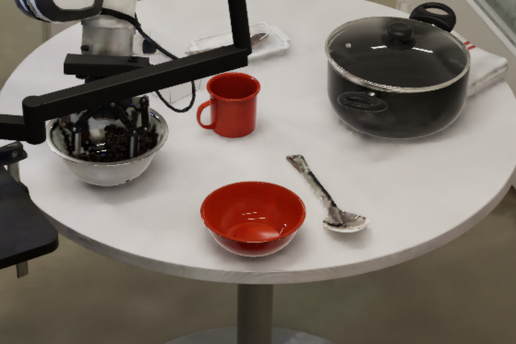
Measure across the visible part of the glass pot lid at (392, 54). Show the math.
Real span: about 24.7 cm
Edge pixels: (325, 54), (468, 54)
Apparent span = 468 - 325 = 143 px
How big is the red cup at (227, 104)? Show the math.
Real span: about 11.5 cm
Edge pixels: (224, 137), (231, 71)
Apparent span = sqrt((231 - 224)^2 + (137 - 71)^2) = 66 px
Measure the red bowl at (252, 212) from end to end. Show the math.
Real span: about 15.8 cm
Edge pixels: (202, 218), (304, 218)
Apparent span = 304 - 202 = 102 px
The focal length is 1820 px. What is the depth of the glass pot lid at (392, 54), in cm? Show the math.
Distance = focal length * real span / apparent span = 1820 * 24.7 / 143 = 314.4 cm
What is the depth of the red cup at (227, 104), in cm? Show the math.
Distance = focal length * real span / apparent span = 1820 * 11.5 / 66 = 317.1 cm
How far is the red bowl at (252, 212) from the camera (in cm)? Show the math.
Distance = focal length * real span / apparent span = 1820 * 15.8 / 102 = 281.9 cm
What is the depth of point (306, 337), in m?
3.788
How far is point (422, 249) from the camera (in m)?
2.857
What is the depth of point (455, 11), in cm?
440.4
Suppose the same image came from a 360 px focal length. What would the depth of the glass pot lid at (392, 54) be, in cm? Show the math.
Distance = focal length * real span / apparent span = 360 * 24.7 / 143 = 62.2 cm
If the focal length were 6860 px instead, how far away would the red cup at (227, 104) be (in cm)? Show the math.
Distance = focal length * real span / apparent span = 6860 * 11.5 / 66 = 1195.3 cm
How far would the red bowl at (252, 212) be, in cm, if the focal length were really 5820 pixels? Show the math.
Distance = focal length * real span / apparent span = 5820 * 15.8 / 102 = 901.5 cm
